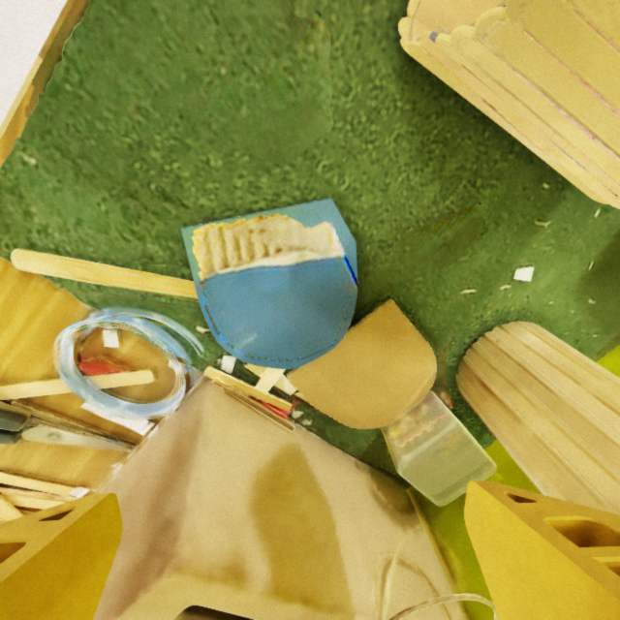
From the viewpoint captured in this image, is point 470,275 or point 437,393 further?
point 437,393

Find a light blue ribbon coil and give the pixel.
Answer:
(60, 345)

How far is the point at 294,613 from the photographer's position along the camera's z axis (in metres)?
0.122

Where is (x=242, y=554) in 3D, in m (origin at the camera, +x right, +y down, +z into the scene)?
(-0.024, 0.087, 0.117)

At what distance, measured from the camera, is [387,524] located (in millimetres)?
201

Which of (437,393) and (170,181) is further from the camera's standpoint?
(437,393)

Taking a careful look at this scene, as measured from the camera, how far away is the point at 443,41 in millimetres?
85

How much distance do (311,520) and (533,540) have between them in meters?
0.115

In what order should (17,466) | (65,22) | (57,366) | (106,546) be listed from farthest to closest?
(17,466)
(57,366)
(65,22)
(106,546)

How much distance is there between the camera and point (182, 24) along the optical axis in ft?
0.376

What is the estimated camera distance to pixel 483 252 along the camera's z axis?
171mm

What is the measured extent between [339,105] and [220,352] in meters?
0.127

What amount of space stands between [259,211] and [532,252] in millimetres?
145

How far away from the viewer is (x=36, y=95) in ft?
0.402

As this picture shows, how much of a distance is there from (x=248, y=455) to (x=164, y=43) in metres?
0.169

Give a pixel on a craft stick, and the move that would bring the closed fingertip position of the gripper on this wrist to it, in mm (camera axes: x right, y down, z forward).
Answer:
(128, 280), offset (-78, -63, 61)

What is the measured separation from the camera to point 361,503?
19.7cm

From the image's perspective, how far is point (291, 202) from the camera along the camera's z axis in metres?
0.146

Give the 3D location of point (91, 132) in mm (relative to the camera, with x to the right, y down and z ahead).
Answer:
(-82, -67, 124)
